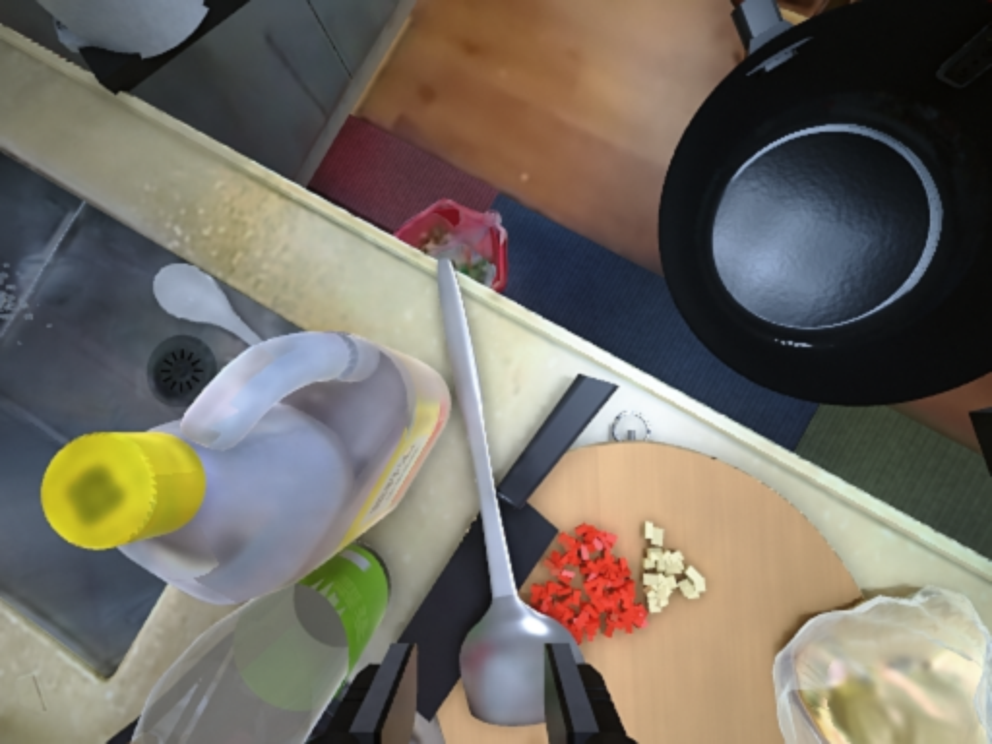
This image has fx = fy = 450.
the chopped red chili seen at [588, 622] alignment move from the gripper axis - Right 7 cm, then down 8 cm
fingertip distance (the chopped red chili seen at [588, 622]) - 24 cm
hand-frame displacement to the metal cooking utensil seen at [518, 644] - Right 2 cm, then down 9 cm, then forward 20 cm
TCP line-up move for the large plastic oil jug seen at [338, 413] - Left 8 cm, then up 7 cm
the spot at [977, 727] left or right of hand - Right
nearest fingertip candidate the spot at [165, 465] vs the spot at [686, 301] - The spot at [165, 465]
